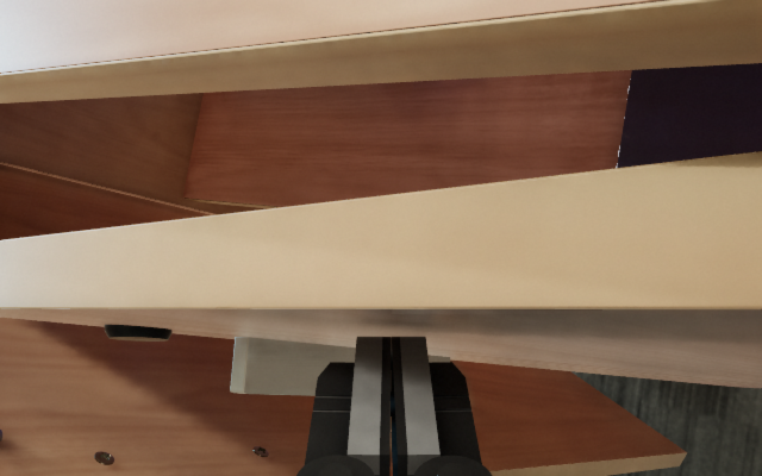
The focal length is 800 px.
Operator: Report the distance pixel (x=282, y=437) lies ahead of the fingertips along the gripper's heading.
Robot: Roughly 9.6 inches.
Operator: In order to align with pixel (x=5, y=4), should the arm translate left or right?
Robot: Left.
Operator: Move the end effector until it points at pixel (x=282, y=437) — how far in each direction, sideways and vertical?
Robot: 2.3 inches to the left; 8.3 inches down.
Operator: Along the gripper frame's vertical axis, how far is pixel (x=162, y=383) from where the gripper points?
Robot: 7.0 inches down.
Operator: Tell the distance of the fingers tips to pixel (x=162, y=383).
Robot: Roughly 13.1 inches.
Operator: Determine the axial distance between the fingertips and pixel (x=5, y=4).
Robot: Roughly 2.4 inches.
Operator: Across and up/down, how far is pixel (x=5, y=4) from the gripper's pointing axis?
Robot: 3.5 inches to the left; 2.5 inches up.
